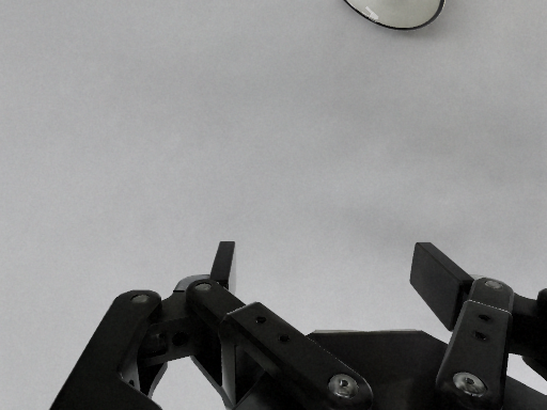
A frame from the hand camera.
Which is closer to your fingertips, pixel column 107, row 64 or pixel column 467, row 265? Reply in plain English.
Answer:
Between pixel column 107, row 64 and pixel column 467, row 265, my fingertips are closest to pixel column 467, row 265.
From the wrist camera, does pixel column 396, row 19 show up left or right of the gripper? Reply in plain English.
Answer:
Compared with the jaws, pixel column 396, row 19 is off to the right.
Along the approach direction, how far is pixel column 396, row 19 past the fingertips? Reply in plain English.
Answer:
The gripper's remaining advance to be level with pixel column 396, row 19 is 0.142 m.
